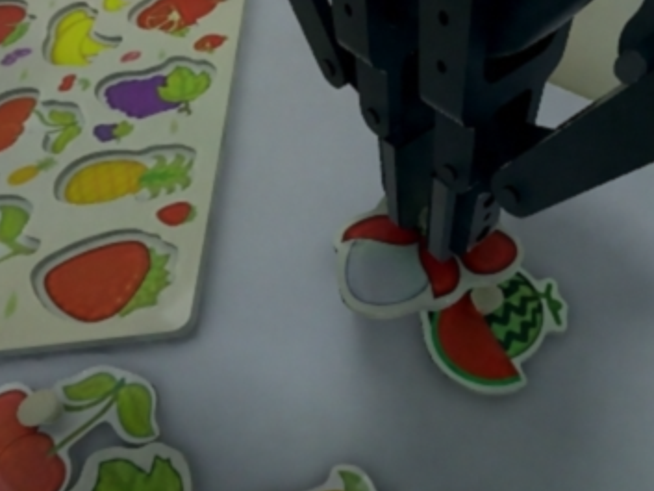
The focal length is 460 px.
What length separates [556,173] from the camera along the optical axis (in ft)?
0.267

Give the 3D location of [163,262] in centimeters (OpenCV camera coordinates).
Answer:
(-6.9, 0.9, 22.6)

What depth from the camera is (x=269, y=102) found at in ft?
0.962

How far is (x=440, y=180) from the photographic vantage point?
11.9 centimetres

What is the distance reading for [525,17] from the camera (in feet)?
0.238

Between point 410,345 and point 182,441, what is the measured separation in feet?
0.301

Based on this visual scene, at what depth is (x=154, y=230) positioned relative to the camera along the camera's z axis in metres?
0.234

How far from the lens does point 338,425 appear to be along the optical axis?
6.74 inches

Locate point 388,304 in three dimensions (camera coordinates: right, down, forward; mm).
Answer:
(21, 20, 146)

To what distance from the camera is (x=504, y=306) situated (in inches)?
7.17

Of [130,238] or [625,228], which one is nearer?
[625,228]

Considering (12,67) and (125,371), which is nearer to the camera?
(125,371)

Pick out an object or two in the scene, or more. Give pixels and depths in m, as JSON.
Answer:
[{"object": "wooden fruit puzzle board", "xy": [56, 173], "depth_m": 0.269}]

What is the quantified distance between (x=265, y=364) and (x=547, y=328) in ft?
0.378

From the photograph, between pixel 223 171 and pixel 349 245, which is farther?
pixel 223 171

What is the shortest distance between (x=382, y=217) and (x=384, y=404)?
7.1 cm

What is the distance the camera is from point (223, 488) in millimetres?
167

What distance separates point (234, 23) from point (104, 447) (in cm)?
27.0
